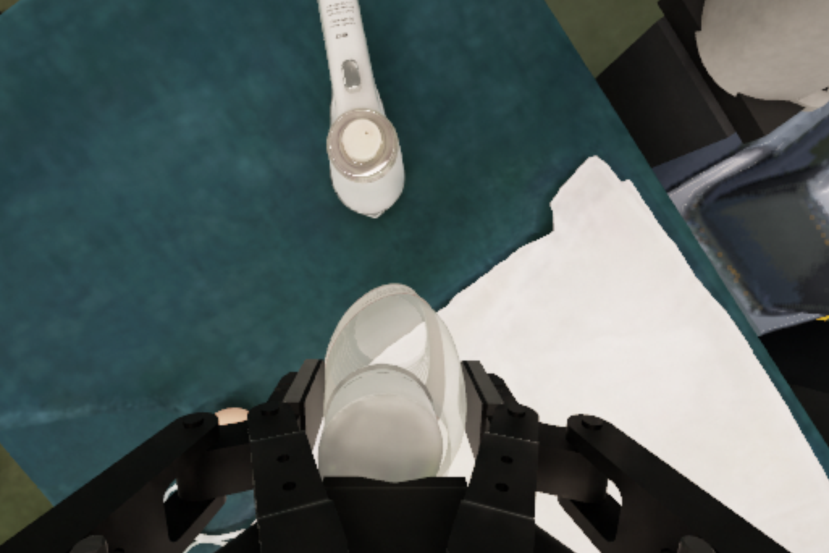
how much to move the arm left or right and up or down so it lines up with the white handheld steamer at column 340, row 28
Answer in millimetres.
left: 39; up: 198

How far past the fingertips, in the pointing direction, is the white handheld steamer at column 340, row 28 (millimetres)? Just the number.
216

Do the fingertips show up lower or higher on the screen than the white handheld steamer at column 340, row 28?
lower

